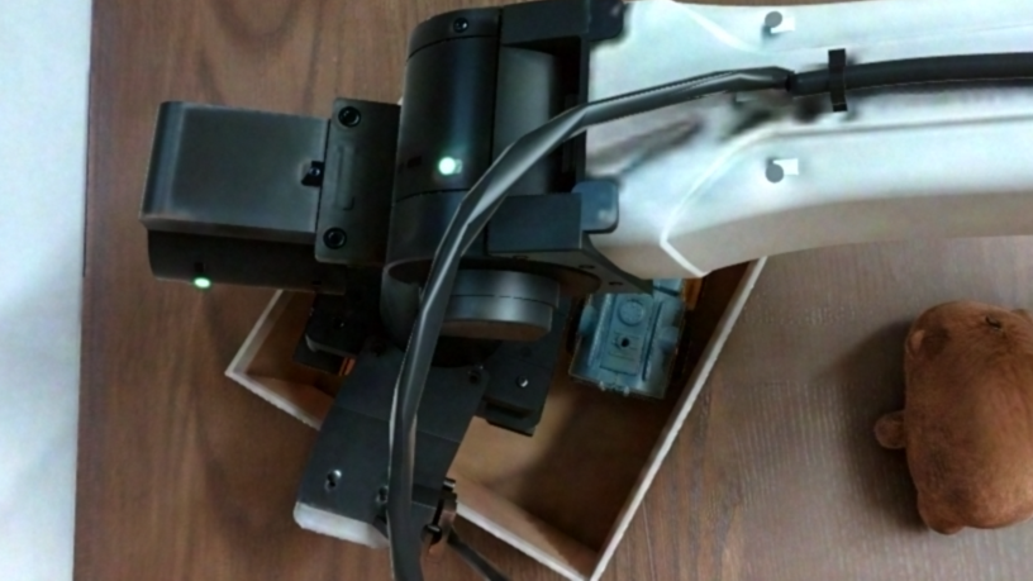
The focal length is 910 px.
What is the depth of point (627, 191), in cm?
20.6
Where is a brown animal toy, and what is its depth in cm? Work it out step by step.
Location: (1001, 398)
Endpoints: (924, 310), (1030, 522)
Size in pixels = √((1030 - 924)² + (522 - 310)²) = 237 px
Actual size ≈ 10.7 cm
Distance from the camera = focal length × actual size / size in pixels = 910 × 10.7 / 237 = 41.1 cm
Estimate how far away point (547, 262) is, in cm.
21.9
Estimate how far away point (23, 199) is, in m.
0.470
